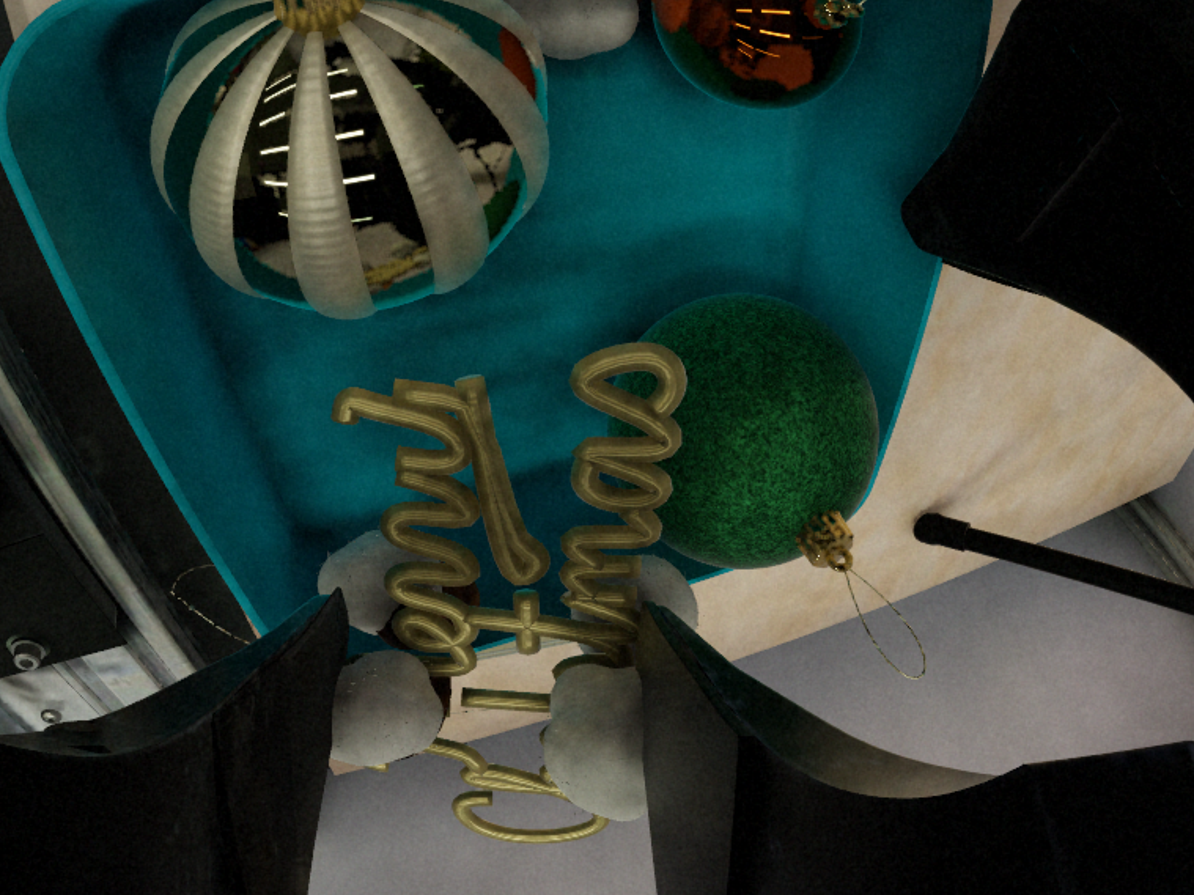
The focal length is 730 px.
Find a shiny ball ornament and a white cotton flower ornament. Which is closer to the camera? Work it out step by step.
Shiny ball ornament: at (762, 18), depth ~ 10.6 cm
White cotton flower ornament: at (592, 769), depth ~ 13.6 cm
Comparison: 10.6 < 13.6
Answer: shiny ball ornament
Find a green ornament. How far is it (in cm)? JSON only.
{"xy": [770, 365], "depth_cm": 15.8}
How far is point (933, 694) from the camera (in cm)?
42.3
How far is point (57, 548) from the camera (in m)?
0.20
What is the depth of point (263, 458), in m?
0.20
